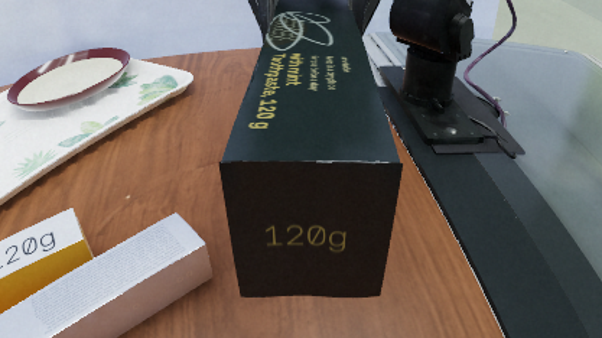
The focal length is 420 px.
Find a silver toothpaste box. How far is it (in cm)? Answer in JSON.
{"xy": [31, 327], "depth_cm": 22.2}
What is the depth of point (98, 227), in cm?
34.2
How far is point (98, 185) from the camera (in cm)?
38.5
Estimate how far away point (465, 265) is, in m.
0.32
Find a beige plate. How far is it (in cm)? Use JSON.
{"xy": [80, 77], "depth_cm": 57.3}
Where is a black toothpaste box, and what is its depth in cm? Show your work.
Location: (302, 205)
Edge pixels: (227, 145), (395, 145)
Span in pixels = 395 − 227 = 168 px
Actual span ≈ 3.7 cm
Depth = focal length × actual span ÷ span in pixels = 420 × 3.7 ÷ 168 = 9.2 cm
